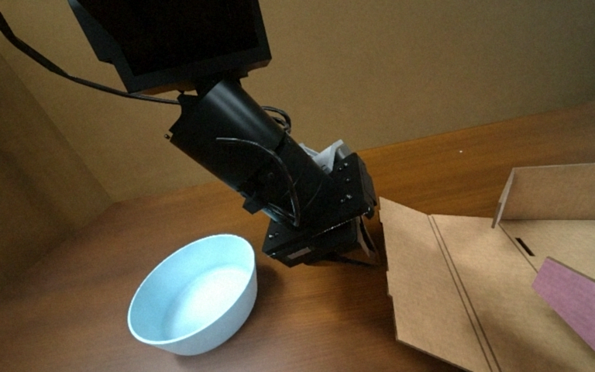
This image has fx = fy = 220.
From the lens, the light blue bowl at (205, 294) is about 25.0 centimetres away.
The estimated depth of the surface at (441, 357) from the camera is 13.5 centimetres.
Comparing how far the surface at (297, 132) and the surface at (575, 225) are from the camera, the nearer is the surface at (575, 225).
